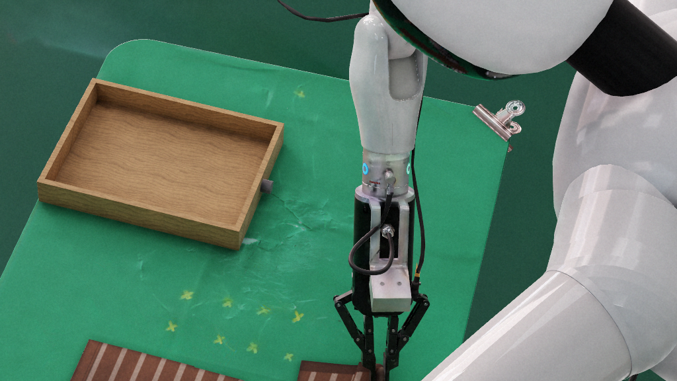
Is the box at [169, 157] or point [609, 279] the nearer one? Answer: Point [609, 279]
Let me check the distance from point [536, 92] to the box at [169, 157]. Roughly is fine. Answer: 128 centimetres
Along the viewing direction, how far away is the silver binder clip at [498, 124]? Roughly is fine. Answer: 247 centimetres
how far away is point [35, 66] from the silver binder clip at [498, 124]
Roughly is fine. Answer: 130 centimetres
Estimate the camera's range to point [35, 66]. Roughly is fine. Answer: 346 centimetres
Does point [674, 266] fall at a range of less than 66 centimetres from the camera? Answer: No
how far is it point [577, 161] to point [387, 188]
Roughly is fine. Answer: 51 centimetres
